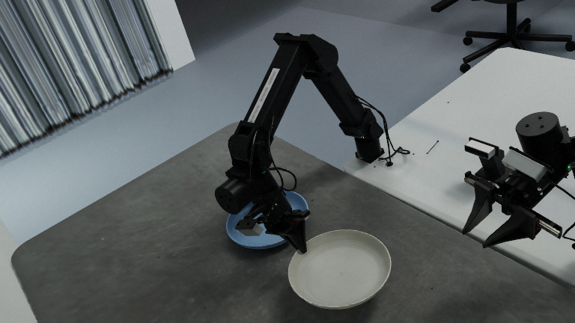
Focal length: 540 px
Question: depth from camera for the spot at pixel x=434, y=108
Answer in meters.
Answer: roughly 1.49 m

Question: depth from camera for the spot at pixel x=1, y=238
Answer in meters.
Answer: roughly 1.58 m

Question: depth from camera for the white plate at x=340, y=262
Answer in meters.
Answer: roughly 1.06 m

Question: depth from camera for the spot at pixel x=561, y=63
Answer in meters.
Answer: roughly 1.51 m

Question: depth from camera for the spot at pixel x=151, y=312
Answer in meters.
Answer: roughly 1.13 m

